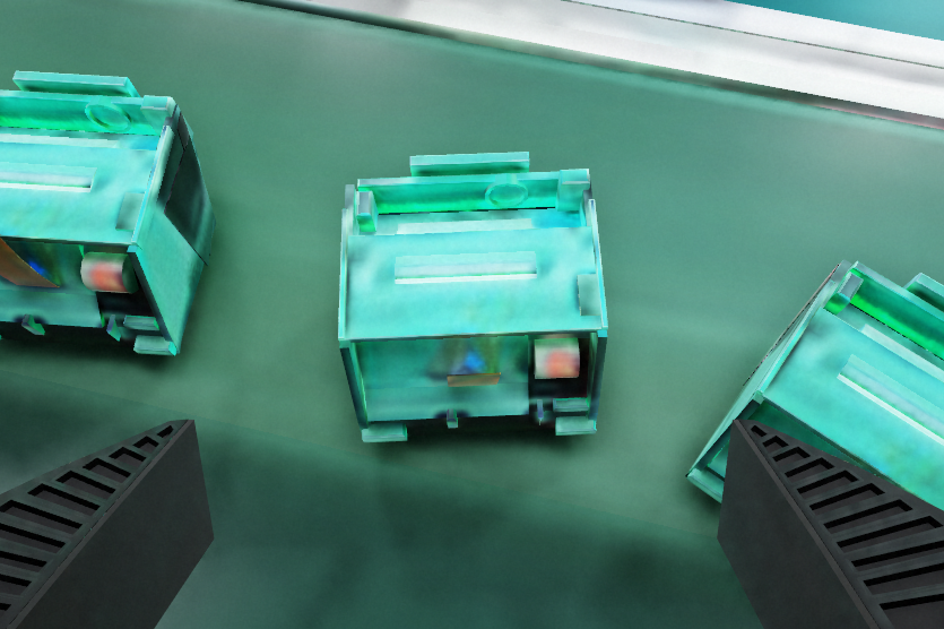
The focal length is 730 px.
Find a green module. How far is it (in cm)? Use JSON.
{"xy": [485, 341], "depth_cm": 20.3}
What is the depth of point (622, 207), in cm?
26.2
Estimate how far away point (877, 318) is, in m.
0.215
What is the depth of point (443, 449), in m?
0.231
